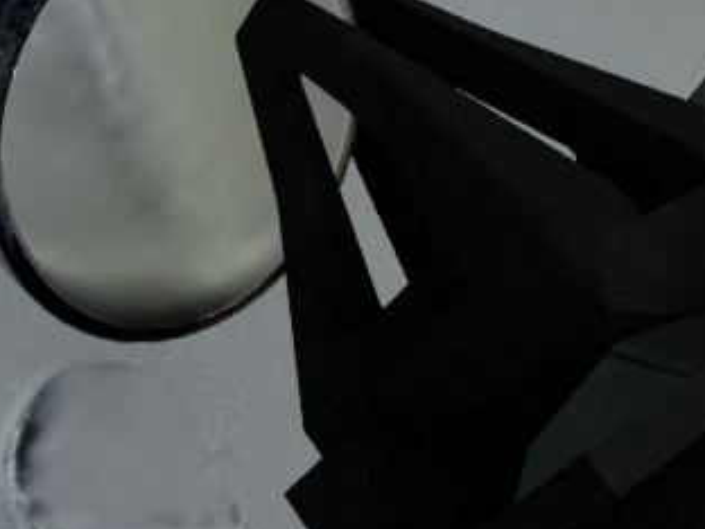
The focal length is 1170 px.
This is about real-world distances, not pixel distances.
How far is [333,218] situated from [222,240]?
0.026 m

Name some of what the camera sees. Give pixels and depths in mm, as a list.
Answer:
- blue-purple mug [32, 48]: 258 mm

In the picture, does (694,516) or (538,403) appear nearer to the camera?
(694,516)

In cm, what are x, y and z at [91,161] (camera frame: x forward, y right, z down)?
(25.0, -5.7, -2.2)

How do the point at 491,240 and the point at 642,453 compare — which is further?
the point at 491,240

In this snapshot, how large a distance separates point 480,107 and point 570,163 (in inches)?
0.69

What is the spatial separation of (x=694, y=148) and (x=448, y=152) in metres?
0.038

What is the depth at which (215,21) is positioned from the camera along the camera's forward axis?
0.232 meters

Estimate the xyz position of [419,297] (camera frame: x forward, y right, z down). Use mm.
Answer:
(191, 10, 5)

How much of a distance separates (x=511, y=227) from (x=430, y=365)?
27 millimetres

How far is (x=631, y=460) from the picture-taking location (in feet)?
0.465

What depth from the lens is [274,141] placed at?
8.32 inches

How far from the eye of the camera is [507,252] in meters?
0.165

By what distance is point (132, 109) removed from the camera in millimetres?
252

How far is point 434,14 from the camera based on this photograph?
0.206 meters

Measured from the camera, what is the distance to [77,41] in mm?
262

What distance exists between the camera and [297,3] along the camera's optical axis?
20.4 cm

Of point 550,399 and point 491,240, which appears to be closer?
point 491,240
